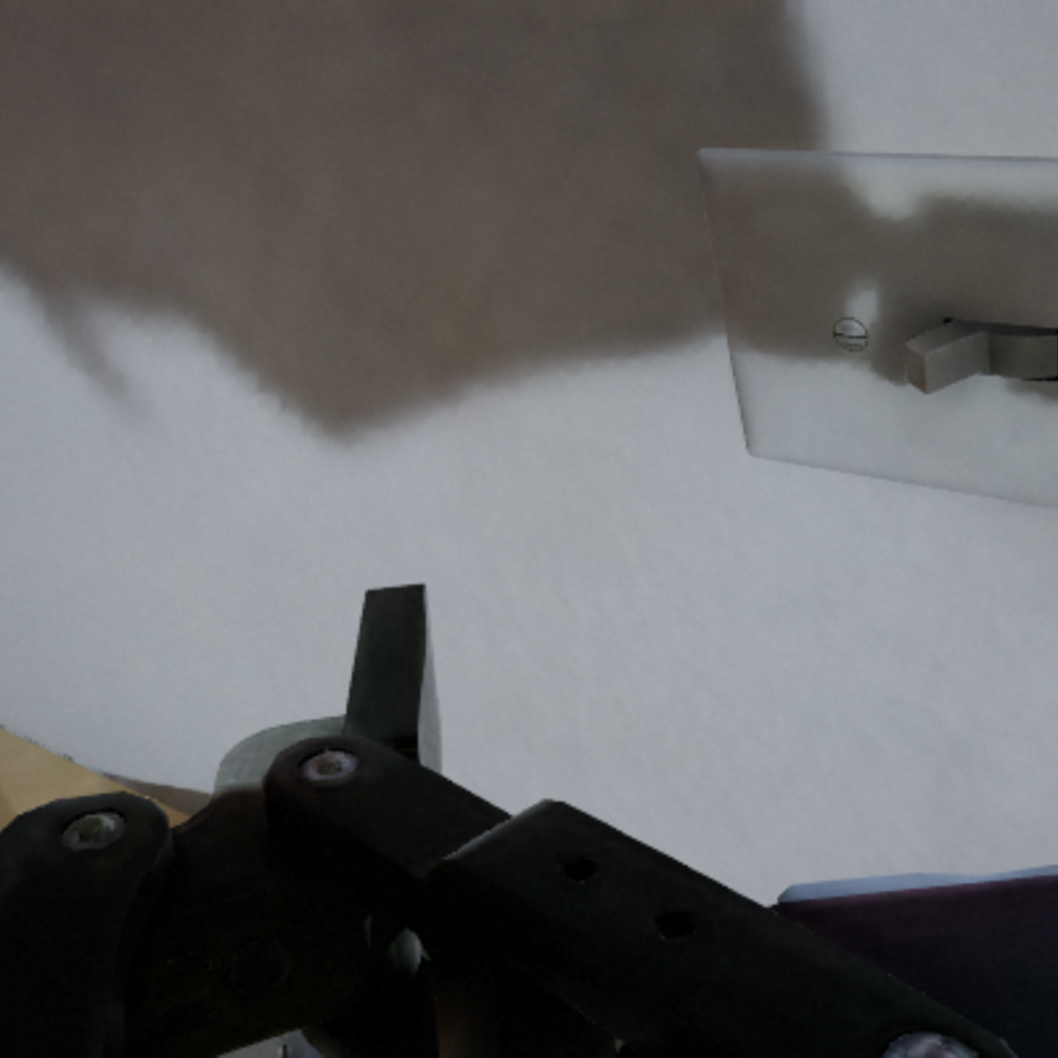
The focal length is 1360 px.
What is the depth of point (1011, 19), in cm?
20.5
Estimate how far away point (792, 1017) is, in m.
0.078
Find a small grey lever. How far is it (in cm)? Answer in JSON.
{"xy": [945, 361], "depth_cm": 23.3}
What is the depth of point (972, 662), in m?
0.292
